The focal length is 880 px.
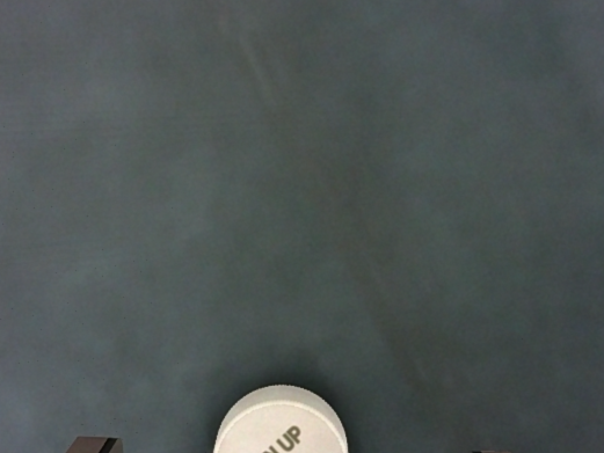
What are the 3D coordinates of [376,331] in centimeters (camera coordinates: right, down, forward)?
(1.7, 2.5, 20.7)

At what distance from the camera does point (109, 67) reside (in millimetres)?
204

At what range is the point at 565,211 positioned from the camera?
0.206 metres

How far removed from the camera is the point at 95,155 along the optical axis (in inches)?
8.05

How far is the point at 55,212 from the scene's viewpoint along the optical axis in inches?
8.07

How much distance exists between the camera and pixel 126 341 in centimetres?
20.7

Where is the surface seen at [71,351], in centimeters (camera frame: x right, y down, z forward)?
(-5.4, 2.9, 20.7)

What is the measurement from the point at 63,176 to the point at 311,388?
76mm

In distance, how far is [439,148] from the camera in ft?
0.672

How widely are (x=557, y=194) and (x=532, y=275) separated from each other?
0.065 feet

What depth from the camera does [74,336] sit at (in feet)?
0.677

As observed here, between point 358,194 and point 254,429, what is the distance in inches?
2.31

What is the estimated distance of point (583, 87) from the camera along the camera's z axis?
0.204 meters

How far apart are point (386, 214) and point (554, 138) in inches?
1.70

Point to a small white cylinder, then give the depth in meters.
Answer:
(254, 441), 0.193 meters
